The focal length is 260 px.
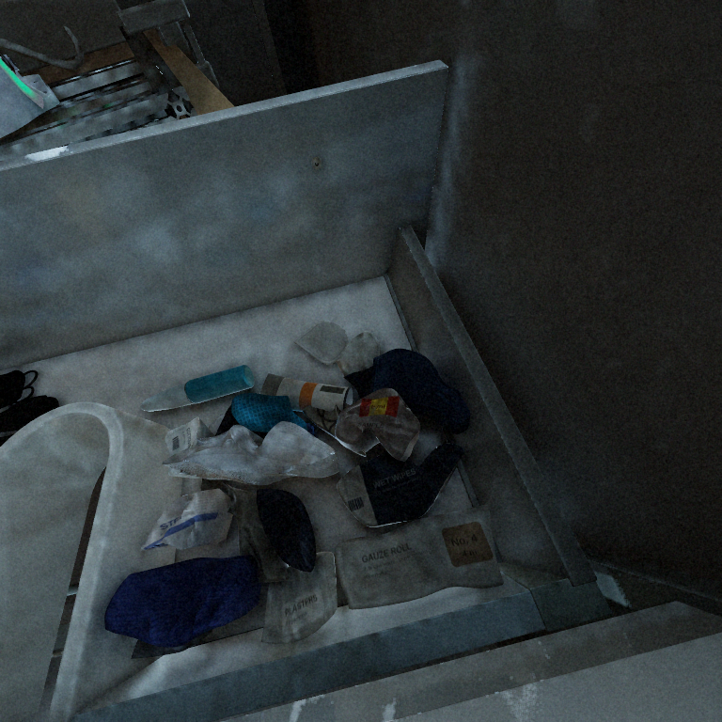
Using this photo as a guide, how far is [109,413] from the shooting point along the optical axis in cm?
22.1

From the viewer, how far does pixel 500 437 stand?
7.19 inches

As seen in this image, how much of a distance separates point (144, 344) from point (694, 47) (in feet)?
1.55

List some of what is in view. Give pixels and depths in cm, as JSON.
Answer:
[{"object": "crumpled whitish sheet", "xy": [258, 466], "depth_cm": 18.0}, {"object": "dark blue pouch", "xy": [455, 416], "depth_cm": 21.6}]

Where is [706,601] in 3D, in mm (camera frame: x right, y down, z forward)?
(126, 88, 96)

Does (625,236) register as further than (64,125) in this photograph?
No

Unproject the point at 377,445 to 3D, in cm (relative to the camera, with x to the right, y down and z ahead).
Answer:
(1.6, 8.1, 25.3)

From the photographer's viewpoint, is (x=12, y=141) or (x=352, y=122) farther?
(x=12, y=141)

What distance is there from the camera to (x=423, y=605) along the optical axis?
0.16 m

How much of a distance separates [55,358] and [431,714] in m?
0.52

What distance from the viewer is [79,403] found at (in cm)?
22.9

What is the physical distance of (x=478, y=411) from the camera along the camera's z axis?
0.20 m

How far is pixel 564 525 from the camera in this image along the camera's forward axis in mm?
156

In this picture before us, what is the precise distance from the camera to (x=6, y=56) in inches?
13.00

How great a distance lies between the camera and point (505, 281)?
0.668 ft

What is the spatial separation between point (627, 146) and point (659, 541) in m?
0.18

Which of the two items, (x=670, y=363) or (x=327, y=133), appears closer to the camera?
(x=670, y=363)

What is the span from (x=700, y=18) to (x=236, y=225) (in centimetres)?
28.7
